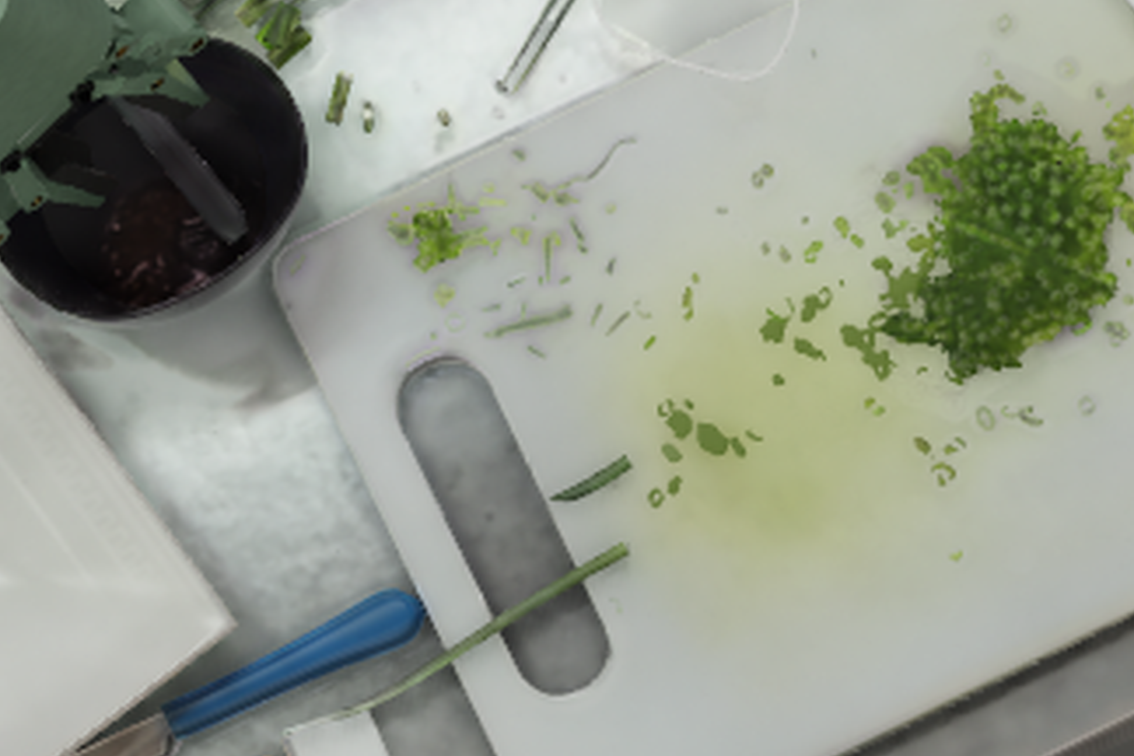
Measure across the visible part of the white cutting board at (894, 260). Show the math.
True size: about 23.9 cm
Edges: (787, 42), (1081, 639)
Size in pixels = sqrt((1081 - 787)^2 + (639 - 42)^2) = 665 px
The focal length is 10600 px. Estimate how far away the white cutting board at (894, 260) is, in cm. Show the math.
Distance = focal length * true size / size in pixels = 10600 * 23.9 / 665 = 381.0 cm
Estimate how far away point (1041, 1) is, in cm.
377.6
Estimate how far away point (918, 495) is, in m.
3.742
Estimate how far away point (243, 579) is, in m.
3.755
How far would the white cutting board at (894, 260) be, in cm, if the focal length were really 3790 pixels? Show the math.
Distance = focal length * true size / size in pixels = 3790 * 23.9 / 665 = 136.2 cm
